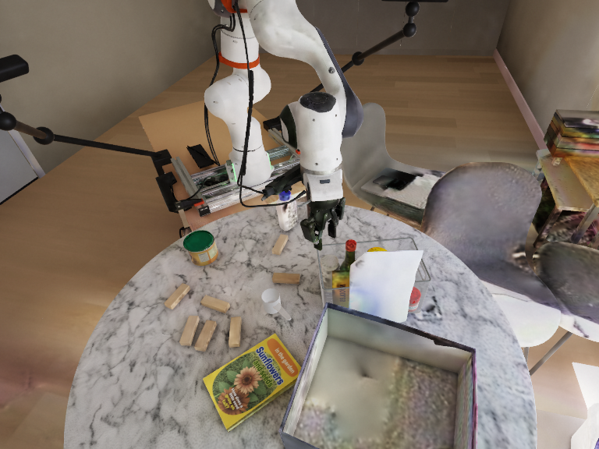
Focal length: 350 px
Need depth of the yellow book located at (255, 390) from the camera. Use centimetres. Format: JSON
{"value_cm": 73.3}
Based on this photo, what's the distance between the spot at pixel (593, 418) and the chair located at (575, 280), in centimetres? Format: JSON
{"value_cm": 45.3}
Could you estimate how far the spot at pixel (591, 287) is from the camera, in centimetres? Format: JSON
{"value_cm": 123.1}
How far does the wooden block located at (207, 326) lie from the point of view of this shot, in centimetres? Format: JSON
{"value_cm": 85.7}
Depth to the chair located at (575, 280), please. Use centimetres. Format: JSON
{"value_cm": 125.3}
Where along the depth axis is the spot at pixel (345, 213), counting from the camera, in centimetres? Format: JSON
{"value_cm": 117.7}
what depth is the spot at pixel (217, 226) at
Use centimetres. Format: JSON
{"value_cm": 116.5}
